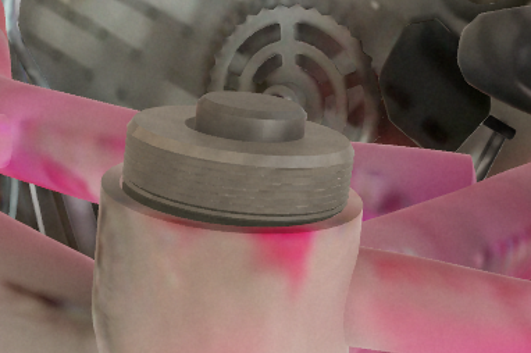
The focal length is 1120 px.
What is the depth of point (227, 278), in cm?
14.7
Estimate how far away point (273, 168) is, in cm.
14.9
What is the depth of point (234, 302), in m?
0.148
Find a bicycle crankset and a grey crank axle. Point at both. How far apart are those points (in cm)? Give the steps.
Bicycle crankset: pixel (281, 79), depth ≈ 82.5 cm
Grey crank axle: pixel (213, 106), depth ≈ 16.0 cm
Difference in the image plane ≈ 3.7 cm
Depth difference = 82.5 - 16.0 = 66.5 cm
Total distance = √(difference in the image plane² + depth difference²) = √(3.7² + 66.5²) = 66.6 cm
